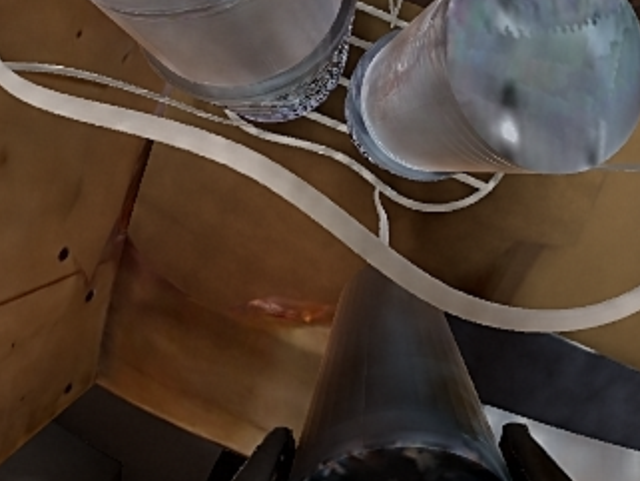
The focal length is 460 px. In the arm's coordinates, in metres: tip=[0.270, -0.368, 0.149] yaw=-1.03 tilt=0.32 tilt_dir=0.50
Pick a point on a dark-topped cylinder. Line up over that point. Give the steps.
Dark-topped cylinder: pixel (373, 358)
Going straight down, the gripper lands at: (389, 296)
Error right in the image ≈ -0.004 m
Error up in the image ≈ 0.016 m, after correcting for the viewing angle (in raw pixels, the point is below the landing spot)
Image right, in the arm's axes = (cos(yaw), sin(yaw)) = (cos(-1.03), sin(-1.03)) = (0.515, -0.857)
Image up, in the arm's axes = (-sin(yaw), cos(yaw)) = (0.857, 0.515)
Move = error right * image right + error up * image up = -0.004 * (0.515, -0.857) + 0.016 * (0.857, 0.515) = (0.012, 0.012) m
Goal = tip + move = (0.270, -0.368) + (0.012, 0.012) = (0.282, -0.356) m
Distance to move = sqrt(0.012^2 + 0.012^2) = 0.017 m
Already lined up (within 0.02 m)? 0.017 < 0.02, so yes
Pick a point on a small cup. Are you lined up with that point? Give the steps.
Small cup: pixel (531, 28)
Going straight down, the gripper lands at: (389, 296)
Error right in the image ≈ 0.026 m
Error up in the image ≈ 0.086 m
Image right, in the arm's axes = (cos(yaw), sin(yaw)) = (cos(-1.03), sin(-1.03)) = (0.515, -0.857)
Image up, in the arm's axes = (-sin(yaw), cos(yaw)) = (0.857, 0.515)
Move = error right * image right + error up * image up = 0.026 * (0.515, -0.857) + 0.086 * (0.857, 0.515) = (0.087, 0.022) m
Goal = tip + move = (0.270, -0.368) + (0.087, 0.022) = (0.357, -0.346) m
Distance to move = sqrt(0.087^2 + 0.022^2) = 0.090 m
Lined up (within 0.02 m)? 0.090 >= 0.02, so no
